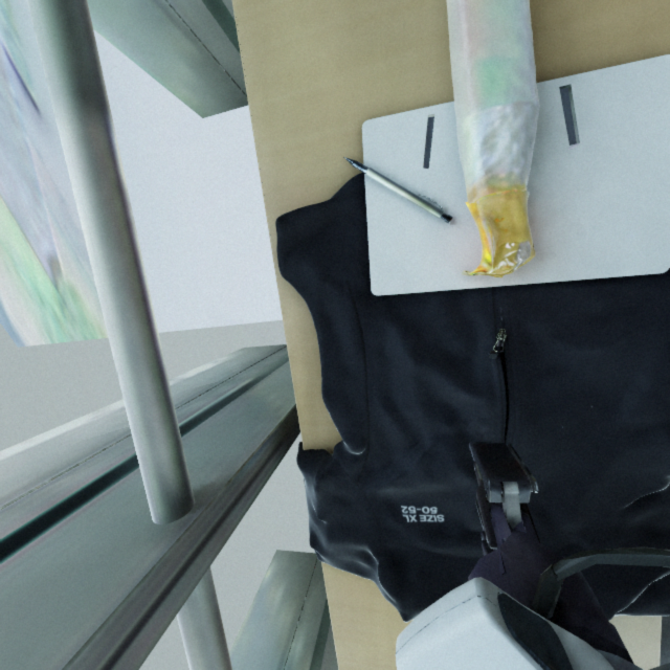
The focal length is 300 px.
Checking: how far is point (406, 423) from my camera right now? Tell me briefly.
387 millimetres from the camera.

Work out how far the pen at (369, 172) is from the camera's viewpoint. Tell me briefly.
Approximately 341 millimetres.

What's farther from the viewpoint: point (272, 194) or point (137, 661)? Answer in a sentence.
That would be point (272, 194).

Figure out whether point (508, 269) or point (332, 347) is nearer the camera. Answer in a sentence.
It's point (508, 269).

